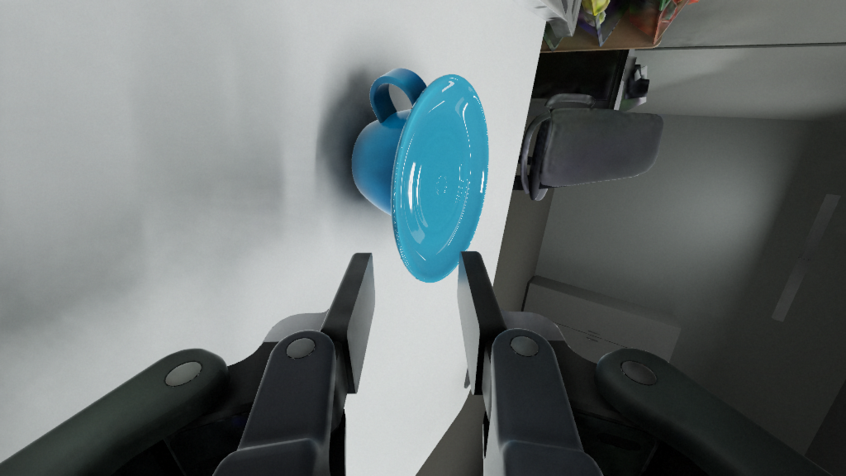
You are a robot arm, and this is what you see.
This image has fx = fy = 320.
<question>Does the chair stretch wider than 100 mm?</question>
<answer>Yes.</answer>
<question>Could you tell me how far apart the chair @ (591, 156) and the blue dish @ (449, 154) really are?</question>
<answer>Approximately 1529 mm.</answer>
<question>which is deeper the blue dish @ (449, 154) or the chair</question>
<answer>Looks like the chair.</answer>
